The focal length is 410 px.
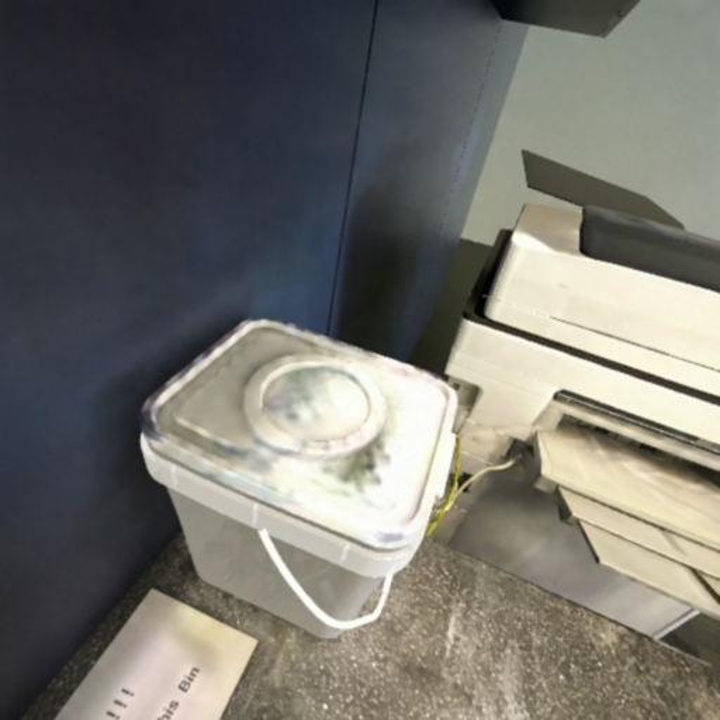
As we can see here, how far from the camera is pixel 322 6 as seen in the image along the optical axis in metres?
0.384

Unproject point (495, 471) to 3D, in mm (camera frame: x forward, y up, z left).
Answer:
(871, -239, -291)

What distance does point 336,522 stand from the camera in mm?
264

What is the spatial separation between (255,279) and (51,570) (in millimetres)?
310

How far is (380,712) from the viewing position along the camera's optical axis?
1.267 ft

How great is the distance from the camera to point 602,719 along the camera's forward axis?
1.351 feet

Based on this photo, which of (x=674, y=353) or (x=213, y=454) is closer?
(x=213, y=454)

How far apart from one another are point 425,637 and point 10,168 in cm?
52.4

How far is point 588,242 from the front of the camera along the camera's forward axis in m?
0.623

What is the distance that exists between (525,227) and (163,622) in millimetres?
724

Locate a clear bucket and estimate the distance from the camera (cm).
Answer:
(290, 568), 34.7 cm

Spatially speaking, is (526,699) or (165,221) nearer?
(165,221)

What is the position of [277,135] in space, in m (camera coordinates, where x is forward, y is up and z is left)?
(0.390, 0.215, 0.079)

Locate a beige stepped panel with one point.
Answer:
(606, 556)

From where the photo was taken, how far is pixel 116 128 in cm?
23.8

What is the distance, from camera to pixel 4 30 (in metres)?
0.176

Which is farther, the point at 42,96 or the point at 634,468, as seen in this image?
the point at 634,468

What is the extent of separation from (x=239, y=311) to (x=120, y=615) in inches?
13.08

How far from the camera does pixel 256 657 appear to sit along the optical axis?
404 millimetres
